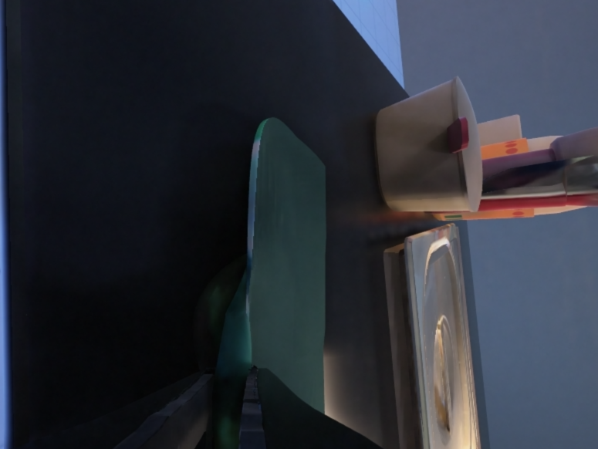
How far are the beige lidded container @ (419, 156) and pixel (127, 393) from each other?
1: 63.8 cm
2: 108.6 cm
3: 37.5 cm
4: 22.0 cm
4

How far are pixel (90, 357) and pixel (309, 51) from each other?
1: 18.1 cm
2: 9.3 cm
1

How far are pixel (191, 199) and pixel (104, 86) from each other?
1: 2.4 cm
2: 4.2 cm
2

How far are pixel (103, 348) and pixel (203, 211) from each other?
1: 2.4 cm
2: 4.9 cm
2

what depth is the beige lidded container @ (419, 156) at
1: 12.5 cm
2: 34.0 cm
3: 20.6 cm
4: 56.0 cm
3

